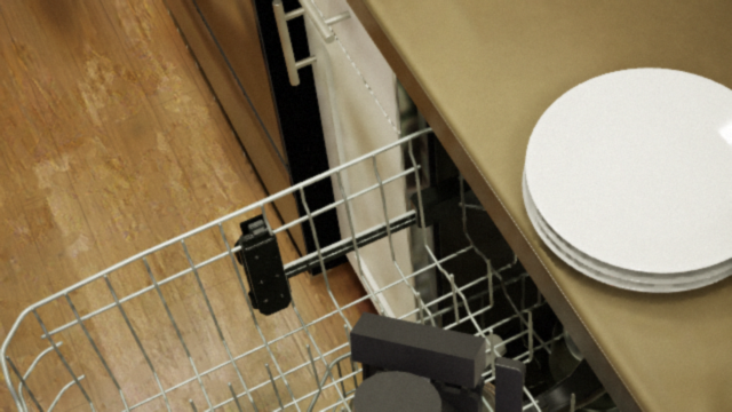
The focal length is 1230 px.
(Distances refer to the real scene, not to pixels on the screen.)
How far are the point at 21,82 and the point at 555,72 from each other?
156.6cm

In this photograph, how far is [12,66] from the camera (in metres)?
2.450

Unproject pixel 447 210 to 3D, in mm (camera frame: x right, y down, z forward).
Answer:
(92, 4, 1381)

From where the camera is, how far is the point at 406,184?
4.587 ft

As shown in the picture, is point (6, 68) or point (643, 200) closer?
point (643, 200)

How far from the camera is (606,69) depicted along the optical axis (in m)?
1.107

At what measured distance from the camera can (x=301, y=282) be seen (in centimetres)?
209.3

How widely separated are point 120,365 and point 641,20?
118.4 centimetres

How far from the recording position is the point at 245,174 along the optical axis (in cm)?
224.0

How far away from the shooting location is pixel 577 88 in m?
1.037

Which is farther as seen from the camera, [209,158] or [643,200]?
[209,158]

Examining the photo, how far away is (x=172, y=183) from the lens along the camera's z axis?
2.242m

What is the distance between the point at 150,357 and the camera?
2029 mm

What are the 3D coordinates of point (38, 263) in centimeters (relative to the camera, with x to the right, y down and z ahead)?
(-57.4, 10.1, 216.0)

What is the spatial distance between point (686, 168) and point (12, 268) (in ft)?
4.797

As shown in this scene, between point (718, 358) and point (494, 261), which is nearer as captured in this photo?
point (718, 358)

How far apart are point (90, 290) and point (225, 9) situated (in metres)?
0.625

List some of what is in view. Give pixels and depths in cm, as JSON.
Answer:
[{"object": "dishwasher rack", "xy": [264, 255], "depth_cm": 127.1}, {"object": "white plate", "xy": [659, 147], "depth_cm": 101.4}]
